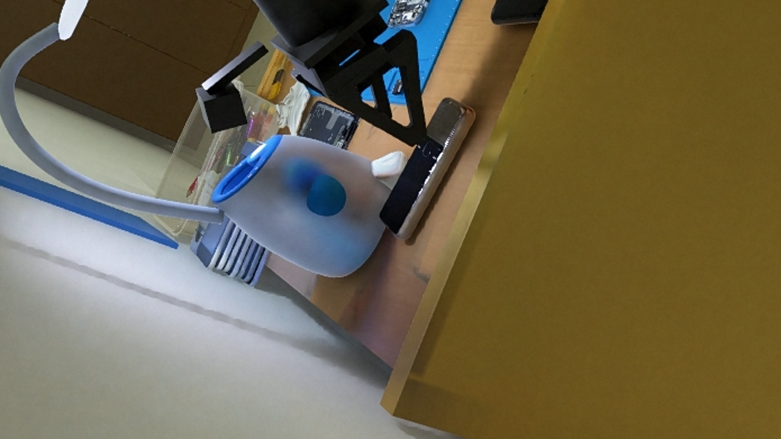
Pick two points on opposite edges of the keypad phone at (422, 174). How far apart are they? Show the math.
Real size ≈ 10.8 cm
Endpoints: (391, 231), (461, 103)
Apparent size = sqrt((461 - 391)^2 + (231 - 103)^2) = 146 px
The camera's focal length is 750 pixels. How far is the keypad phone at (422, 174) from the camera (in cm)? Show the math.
Depth = focal length * real size / apparent size = 750 * 10.8 / 146 = 55.5 cm
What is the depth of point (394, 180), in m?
0.597
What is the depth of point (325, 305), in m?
0.626
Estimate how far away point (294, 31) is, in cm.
48.4
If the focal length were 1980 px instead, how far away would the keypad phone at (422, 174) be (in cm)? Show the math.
Depth = focal length * real size / apparent size = 1980 * 10.8 / 146 = 146.5 cm
